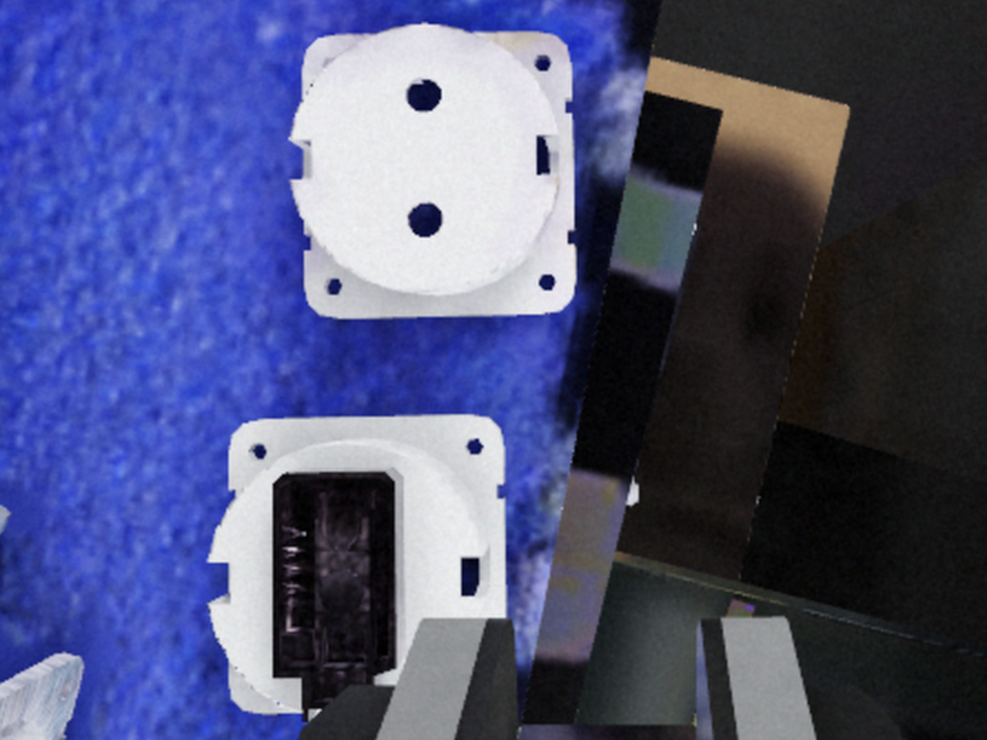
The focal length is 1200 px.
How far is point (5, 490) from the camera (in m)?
0.196
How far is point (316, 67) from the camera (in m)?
0.198
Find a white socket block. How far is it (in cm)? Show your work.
Position in the image: (489, 224)
Edge pixels: (428, 24), (434, 316)
Size in pixels = √((434 - 428)² + (316 - 24)²) = 292 px
Actual size ≈ 4.7 cm
Distance = focal length × actual size / size in pixels = 1200 × 4.7 / 292 = 19.3 cm
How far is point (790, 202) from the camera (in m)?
0.832
